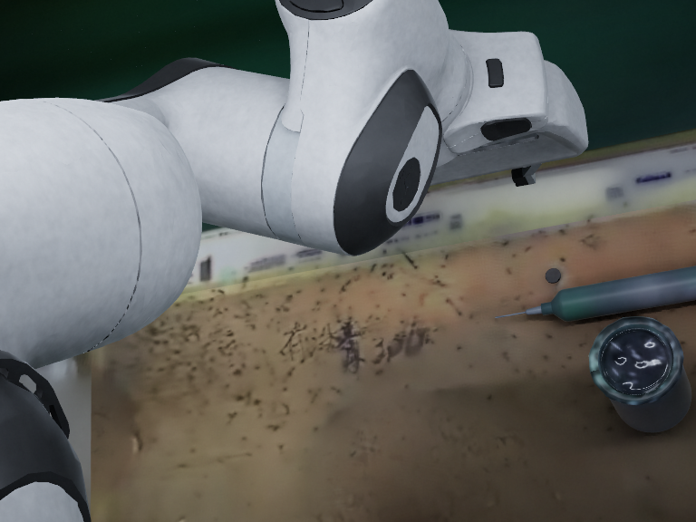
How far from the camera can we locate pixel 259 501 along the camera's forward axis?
1.102 meters

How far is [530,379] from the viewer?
3.488 feet

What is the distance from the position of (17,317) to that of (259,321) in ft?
2.268

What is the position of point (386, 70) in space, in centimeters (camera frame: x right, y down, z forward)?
(2.2, -10.7, 74.1)

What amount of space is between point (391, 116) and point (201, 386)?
48.9cm

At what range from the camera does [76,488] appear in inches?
17.15

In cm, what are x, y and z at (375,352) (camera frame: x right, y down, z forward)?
(2.3, 7.7, 111.7)

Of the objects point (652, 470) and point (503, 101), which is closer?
point (503, 101)

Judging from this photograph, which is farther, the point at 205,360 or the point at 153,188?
the point at 205,360

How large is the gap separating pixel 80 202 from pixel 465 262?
65.3 centimetres

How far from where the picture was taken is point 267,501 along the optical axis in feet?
3.608

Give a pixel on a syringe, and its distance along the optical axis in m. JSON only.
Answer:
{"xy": [614, 300], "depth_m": 1.037}

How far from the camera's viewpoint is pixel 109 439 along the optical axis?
3.847ft

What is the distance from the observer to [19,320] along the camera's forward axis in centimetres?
47.8

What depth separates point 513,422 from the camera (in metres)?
1.054

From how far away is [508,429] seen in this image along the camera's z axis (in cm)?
105.4

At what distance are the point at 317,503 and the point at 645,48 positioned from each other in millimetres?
487

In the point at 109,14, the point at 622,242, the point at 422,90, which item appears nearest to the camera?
the point at 422,90
